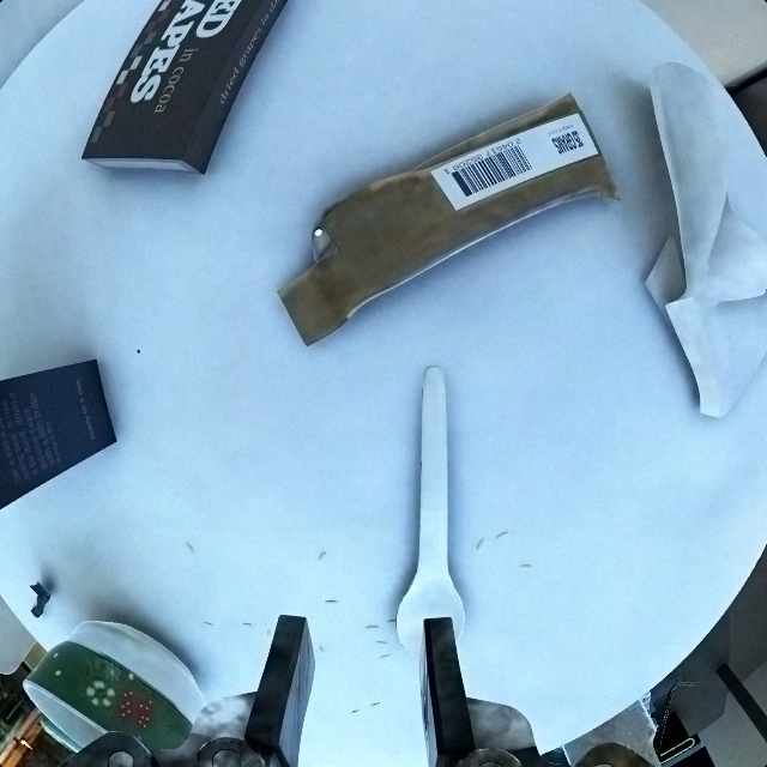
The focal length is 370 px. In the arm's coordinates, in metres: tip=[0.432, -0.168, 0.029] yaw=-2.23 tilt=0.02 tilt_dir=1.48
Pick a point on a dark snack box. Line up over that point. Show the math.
Dark snack box: at (175, 109)
Spot straight below the gripper: (376, 506)
Gap right in the image ≈ -0.078 m
Gap up in the image ≈ 0.167 m
Image right, in the arm's axes = (cos(yaw), sin(yaw)) = (cos(-2.23), sin(-2.23)) = (-0.612, -0.790)
Image up, in the arm's axes = (-sin(yaw), cos(yaw)) = (0.790, -0.612)
Move = gap right * image right + gap up * image up = -0.078 * (-0.612, -0.790) + 0.167 * (0.790, -0.612) = (0.180, -0.041) m
New position = tip + move = (0.432, -0.168) + (0.180, -0.041) = (0.612, -0.209) m
Length of the move = sqrt(0.180^2 + (-0.041)^2) = 0.185 m
Lined up to begin with (within 0.02 m)? 0.185 >= 0.02, so no
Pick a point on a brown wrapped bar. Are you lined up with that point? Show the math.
Brown wrapped bar: at (393, 246)
Spot straight below the gripper: (376, 506)
Gap right in the image ≈ 0.007 m
Gap up in the image ≈ 0.103 m
Image right, in the arm's axes = (cos(yaw), sin(yaw)) = (cos(-2.23), sin(-2.23)) = (-0.612, -0.790)
Image up, in the arm's axes = (-sin(yaw), cos(yaw)) = (0.790, -0.612)
Move = gap right * image right + gap up * image up = 0.007 * (-0.612, -0.790) + 0.103 * (0.790, -0.612) = (0.077, -0.069) m
New position = tip + move = (0.432, -0.168) + (0.077, -0.069) = (0.509, -0.237) m
Length of the move = sqrt(0.077^2 + (-0.069)^2) = 0.103 m
Lined up (within 0.02 m)? 0.103 >= 0.02, so no
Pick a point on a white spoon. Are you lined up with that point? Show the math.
White spoon: at (436, 584)
Spot straight below the gripper: (376, 506)
Gap right in the image ≈ 0.029 m
Gap up in the image ≈ -0.044 m
Image right, in the arm's axes = (cos(yaw), sin(yaw)) = (cos(-2.23), sin(-2.23)) = (-0.612, -0.790)
Image up, in the arm's axes = (-sin(yaw), cos(yaw)) = (0.790, -0.612)
Move = gap right * image right + gap up * image up = 0.029 * (-0.612, -0.790) + (-0.044) * (0.790, -0.612) = (-0.053, 0.004) m
New position = tip + move = (0.432, -0.168) + (-0.053, 0.004) = (0.379, -0.164) m
Length of the move = sqrt((-0.053)^2 + 0.004^2) = 0.053 m
Lined up (within 0.02 m)? 0.053 >= 0.02, so no
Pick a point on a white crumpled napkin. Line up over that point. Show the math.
White crumpled napkin: at (696, 110)
Spot straight below the gripper: (376, 506)
Gap right in the image ≈ 0.126 m
Gap up in the image ≈ 0.169 m
Image right, in the arm's axes = (cos(yaw), sin(yaw)) = (cos(-2.23), sin(-2.23)) = (-0.612, -0.790)
Image up, in the arm's axes = (-sin(yaw), cos(yaw)) = (0.790, -0.612)
Move = gap right * image right + gap up * image up = 0.126 * (-0.612, -0.790) + 0.169 * (0.790, -0.612) = (0.056, -0.203) m
New position = tip + move = (0.432, -0.168) + (0.056, -0.203) = (0.488, -0.371) m
Length of the move = sqrt(0.056^2 + (-0.203)^2) = 0.211 m
Lined up to begin with (within 0.02 m)? 0.211 >= 0.02, so no
